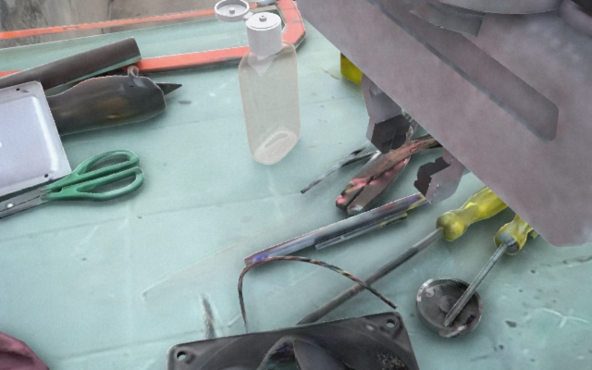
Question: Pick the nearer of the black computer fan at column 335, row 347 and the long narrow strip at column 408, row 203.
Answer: the black computer fan

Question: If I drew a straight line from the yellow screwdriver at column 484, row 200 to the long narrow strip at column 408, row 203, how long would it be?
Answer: around 4.9 cm

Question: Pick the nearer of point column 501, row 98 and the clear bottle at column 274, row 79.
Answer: point column 501, row 98

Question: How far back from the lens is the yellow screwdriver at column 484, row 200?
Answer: around 37.4 cm

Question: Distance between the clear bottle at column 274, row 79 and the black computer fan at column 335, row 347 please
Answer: around 18.0 cm

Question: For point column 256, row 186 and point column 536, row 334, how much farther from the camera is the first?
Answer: around 9.6 cm

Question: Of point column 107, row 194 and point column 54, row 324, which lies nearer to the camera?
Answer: point column 54, row 324

